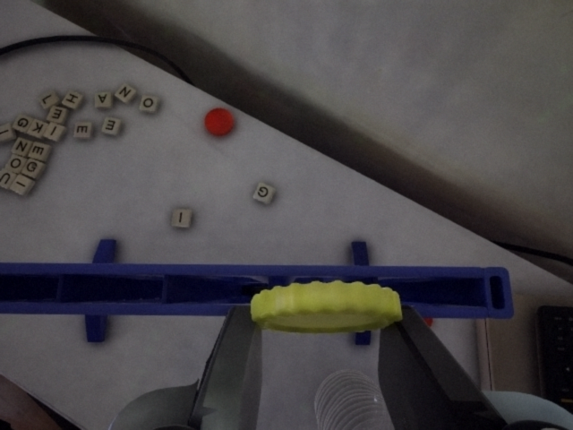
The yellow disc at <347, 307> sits 6.1 cm from the camera.
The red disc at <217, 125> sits 38.4 cm from the camera.
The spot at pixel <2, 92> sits 40.1 cm from the camera.
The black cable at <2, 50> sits 40.3 cm from the camera.
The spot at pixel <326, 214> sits 36.8 cm from the camera.
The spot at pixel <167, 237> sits 36.3 cm from the camera.
